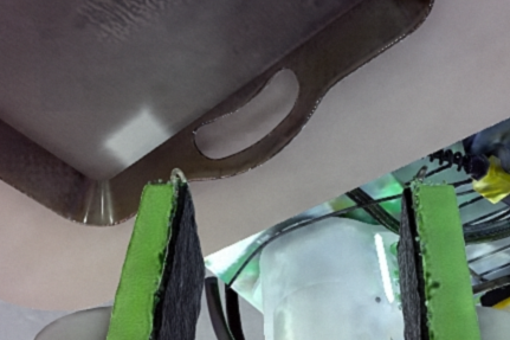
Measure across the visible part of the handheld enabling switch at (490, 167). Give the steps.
Actual size ≈ 4.7 cm
Edges: (475, 190), (504, 146)
Apparent size = √((504 - 475)² + (190 - 146)²) = 53 px
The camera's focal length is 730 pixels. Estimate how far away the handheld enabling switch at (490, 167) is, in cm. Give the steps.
Depth = focal length × actual size / apparent size = 730 × 4.7 / 53 = 64.7 cm
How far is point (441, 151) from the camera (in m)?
0.634
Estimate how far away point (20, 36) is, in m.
0.409
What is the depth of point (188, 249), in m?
0.125
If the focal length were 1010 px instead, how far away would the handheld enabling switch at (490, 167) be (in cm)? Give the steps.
Depth = focal length × actual size / apparent size = 1010 × 4.7 / 53 = 89.6 cm
